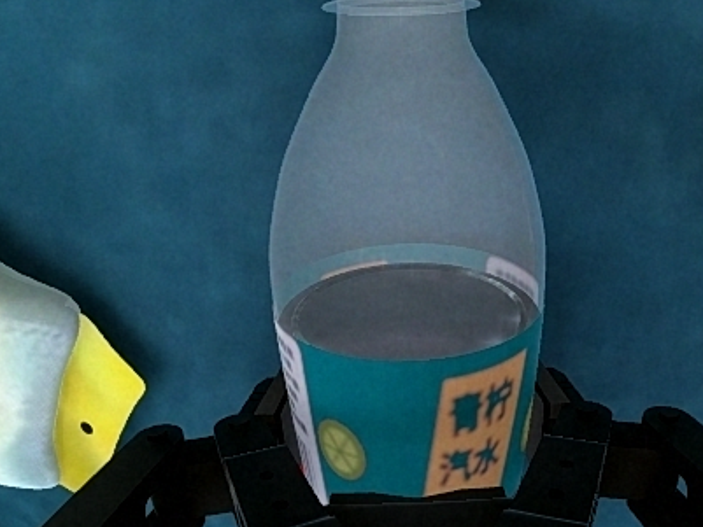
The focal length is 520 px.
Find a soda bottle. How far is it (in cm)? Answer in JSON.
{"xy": [461, 244], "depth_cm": 8.5}
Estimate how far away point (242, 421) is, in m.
0.11
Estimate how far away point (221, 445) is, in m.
0.10
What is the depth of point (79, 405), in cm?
16.1
